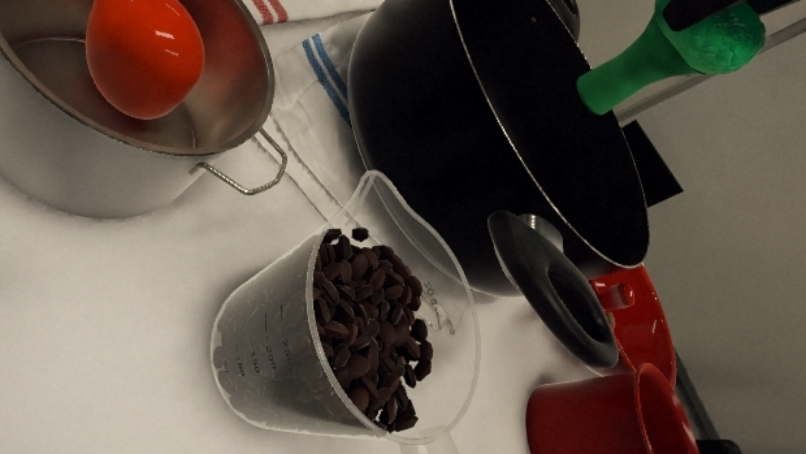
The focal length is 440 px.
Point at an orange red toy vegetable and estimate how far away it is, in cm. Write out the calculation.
Location: (130, 72)
Edge pixels: (97, 87), (181, 3)
Size in pixels = √((181 − 97)² + (87 − 3)²) = 119 px
Physical size ≈ 5.0 cm
Distance from the camera = focal length × physical size / size in pixels = 440 × 5.0 / 119 = 18.5 cm
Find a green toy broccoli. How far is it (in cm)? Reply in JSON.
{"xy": [609, 81], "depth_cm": 22.9}
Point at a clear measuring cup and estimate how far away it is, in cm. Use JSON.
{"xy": [300, 393], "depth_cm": 13.6}
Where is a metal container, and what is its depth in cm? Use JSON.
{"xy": [43, 102], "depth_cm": 12.2}
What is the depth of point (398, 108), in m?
0.239
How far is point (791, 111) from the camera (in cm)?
88.8
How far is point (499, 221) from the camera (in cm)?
18.8
